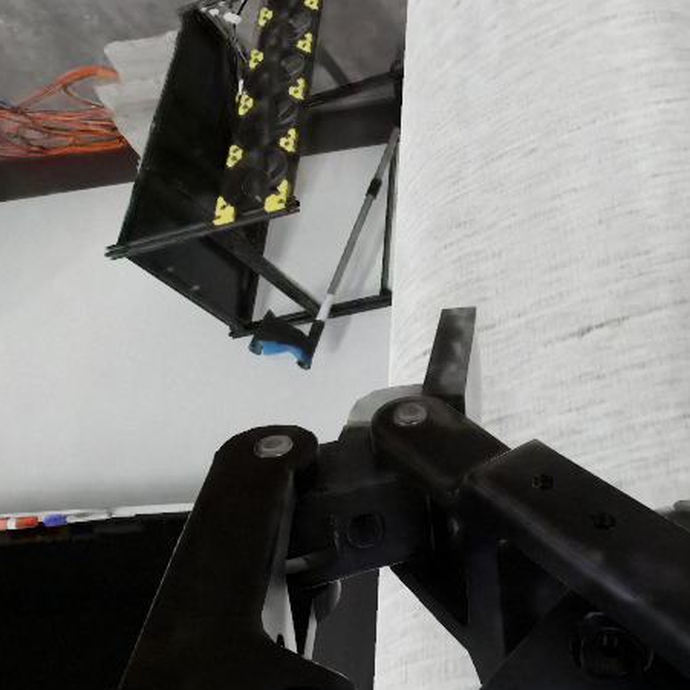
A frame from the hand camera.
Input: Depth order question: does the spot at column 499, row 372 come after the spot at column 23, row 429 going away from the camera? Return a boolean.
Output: False
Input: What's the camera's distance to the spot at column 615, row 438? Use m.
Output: Approximately 0.178m.
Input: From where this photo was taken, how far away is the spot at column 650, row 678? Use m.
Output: Maybe 0.074m.
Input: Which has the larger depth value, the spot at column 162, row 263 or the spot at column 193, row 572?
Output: It would be the spot at column 162, row 263.
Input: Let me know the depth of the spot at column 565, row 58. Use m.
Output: It's about 0.234m away.
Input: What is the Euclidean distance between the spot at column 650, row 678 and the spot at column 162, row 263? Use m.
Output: Estimated: 1.503m.
